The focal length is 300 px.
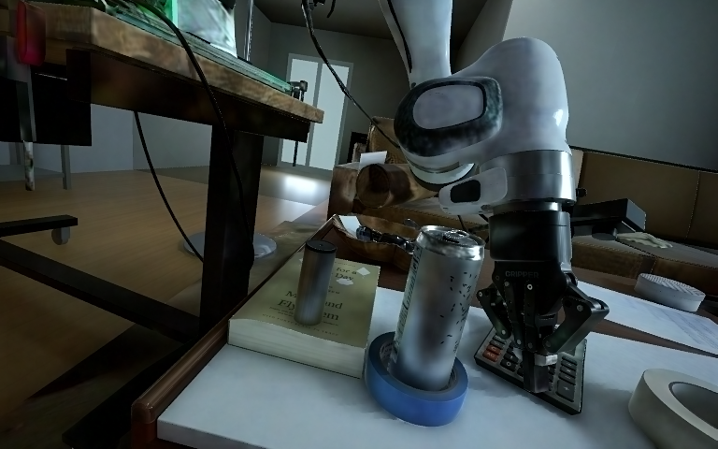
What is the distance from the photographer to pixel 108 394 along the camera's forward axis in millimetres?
662

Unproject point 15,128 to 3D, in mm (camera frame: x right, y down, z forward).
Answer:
(-978, -273, 857)

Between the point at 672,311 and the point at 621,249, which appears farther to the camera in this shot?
the point at 621,249

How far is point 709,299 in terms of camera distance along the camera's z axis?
31.21 inches

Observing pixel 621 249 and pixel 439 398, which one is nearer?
pixel 439 398

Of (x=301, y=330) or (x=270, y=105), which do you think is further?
(x=270, y=105)

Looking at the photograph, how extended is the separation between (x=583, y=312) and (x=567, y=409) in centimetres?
11.0

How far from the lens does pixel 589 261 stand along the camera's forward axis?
1.282 meters

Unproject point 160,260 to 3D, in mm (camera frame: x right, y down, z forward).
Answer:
(-880, 159, 1333)

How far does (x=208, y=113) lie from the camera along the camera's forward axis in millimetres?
503

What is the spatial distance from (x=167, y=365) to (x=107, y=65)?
0.544 meters

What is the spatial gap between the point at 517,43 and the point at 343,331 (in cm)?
34.0

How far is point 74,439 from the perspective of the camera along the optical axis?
0.466 metres

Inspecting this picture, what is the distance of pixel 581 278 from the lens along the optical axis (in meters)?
0.740

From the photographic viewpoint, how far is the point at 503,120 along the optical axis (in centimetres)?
30.0

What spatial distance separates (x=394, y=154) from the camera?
1.800 metres

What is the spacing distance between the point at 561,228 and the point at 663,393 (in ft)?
0.597
